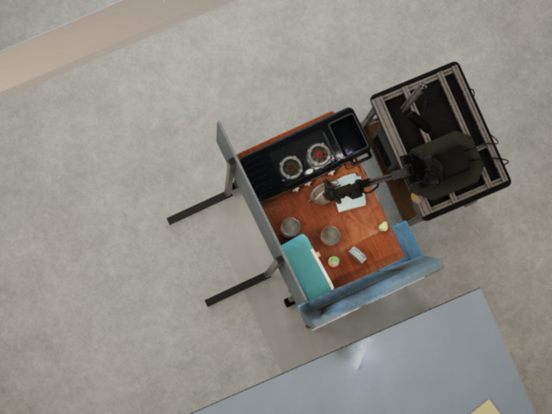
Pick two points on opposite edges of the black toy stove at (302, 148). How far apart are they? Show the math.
Real size ≈ 18.1 cm
Edges: (295, 132), (316, 177)
Size in the image = √((316 - 295)² + (177 - 132)²) = 50 px
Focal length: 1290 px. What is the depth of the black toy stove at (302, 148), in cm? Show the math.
Depth = focal length · real size / size in the image = 1290 · 18.1 / 50 = 467.0 cm
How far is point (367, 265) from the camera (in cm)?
460.7
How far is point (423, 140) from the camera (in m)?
4.674
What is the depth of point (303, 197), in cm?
462.1
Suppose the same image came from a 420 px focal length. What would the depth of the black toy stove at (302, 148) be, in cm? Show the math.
Depth = focal length · real size / size in the image = 420 · 18.1 / 50 = 152.0 cm
